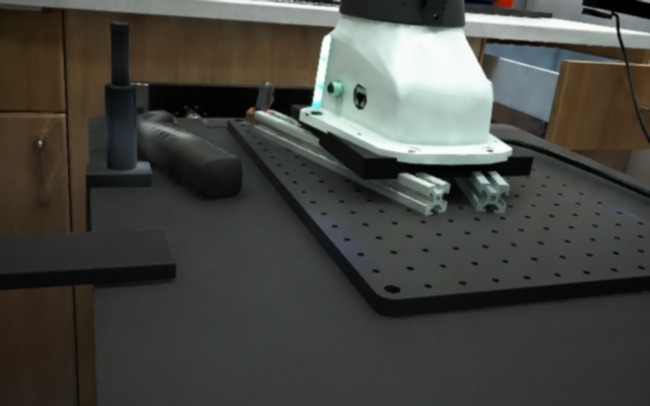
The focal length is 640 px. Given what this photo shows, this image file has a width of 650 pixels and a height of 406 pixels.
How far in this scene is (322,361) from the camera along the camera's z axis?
341mm

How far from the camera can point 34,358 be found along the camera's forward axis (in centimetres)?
115.7

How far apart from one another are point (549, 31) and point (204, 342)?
1.135m

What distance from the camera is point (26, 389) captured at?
1.173m

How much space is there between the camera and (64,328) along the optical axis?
3.795ft

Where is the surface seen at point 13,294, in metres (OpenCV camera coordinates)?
(-0.534, 0.158, 1.103)

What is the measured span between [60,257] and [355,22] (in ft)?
1.161

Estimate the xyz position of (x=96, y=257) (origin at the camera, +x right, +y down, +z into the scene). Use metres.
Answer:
(-0.141, 0.034, 0.399)

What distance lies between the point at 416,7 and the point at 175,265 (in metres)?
0.331

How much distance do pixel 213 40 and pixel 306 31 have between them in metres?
0.163

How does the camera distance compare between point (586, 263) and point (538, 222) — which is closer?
point (586, 263)

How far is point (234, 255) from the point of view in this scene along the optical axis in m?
0.453

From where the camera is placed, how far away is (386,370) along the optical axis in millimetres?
339

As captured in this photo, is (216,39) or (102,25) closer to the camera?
(102,25)

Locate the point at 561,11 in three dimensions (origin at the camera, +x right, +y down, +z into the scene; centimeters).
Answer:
(65.3, -52.9, 177.9)

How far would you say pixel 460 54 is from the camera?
584 millimetres

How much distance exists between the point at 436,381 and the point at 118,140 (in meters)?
0.349

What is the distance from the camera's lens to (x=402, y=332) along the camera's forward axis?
378mm

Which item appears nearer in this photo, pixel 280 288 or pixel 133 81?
pixel 280 288

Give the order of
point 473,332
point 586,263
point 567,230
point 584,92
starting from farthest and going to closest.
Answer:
1. point 584,92
2. point 567,230
3. point 586,263
4. point 473,332

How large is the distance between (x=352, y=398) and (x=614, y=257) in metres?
0.273

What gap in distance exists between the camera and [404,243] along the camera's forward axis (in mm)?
471

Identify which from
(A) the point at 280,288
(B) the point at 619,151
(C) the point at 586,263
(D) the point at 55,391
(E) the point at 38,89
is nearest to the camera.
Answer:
(A) the point at 280,288
